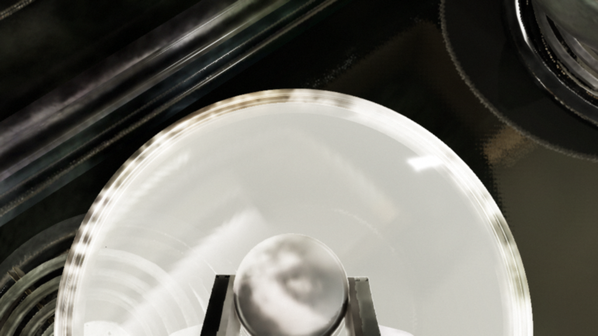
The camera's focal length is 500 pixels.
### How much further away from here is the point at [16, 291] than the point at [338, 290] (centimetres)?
13.8 cm

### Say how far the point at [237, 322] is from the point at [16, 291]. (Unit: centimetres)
19.8 cm

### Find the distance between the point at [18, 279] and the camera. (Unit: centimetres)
31.0 cm

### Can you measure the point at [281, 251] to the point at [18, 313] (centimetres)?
21.4 cm

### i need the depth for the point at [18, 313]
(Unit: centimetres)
29.3 cm

